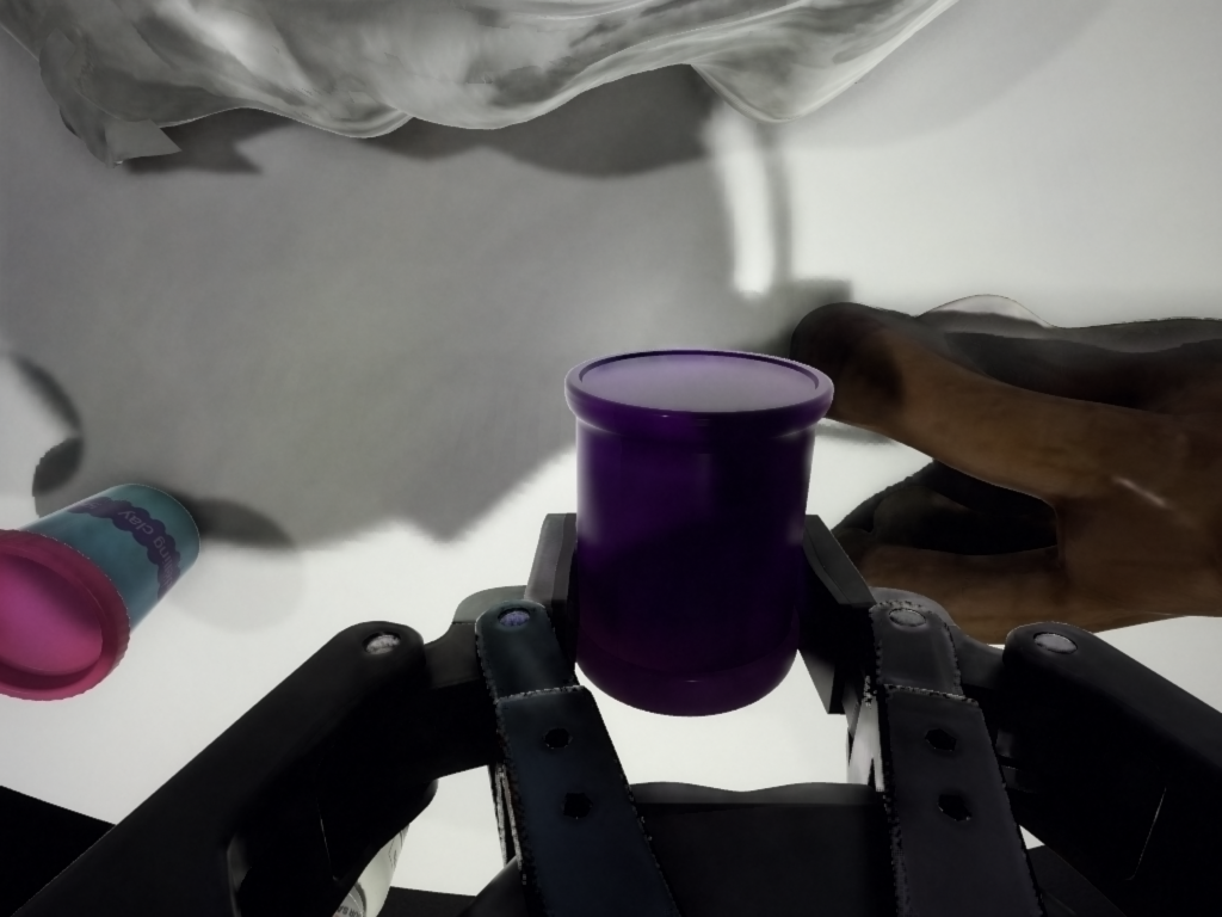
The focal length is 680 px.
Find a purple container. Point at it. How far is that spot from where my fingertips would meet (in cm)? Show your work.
Where the fingertips would meet: at (678, 549), depth: about 14.9 cm
Purple container: at (696, 553), depth: about 10.8 cm
Forward = object depth - fingertip depth = 10.8 - 14.9 = -4.1 cm
Right of the fingertips: about -0.1 cm
Down from the fingertips: about -0.5 cm
Distance = sqrt(forward^2 + right^2 + down^2) = sqrt((-4.1)^2 + (-0.1)^2 + (-0.5)^2) = 4.1 cm
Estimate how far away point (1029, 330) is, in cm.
20.6
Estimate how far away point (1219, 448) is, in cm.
15.4
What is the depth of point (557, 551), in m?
0.127
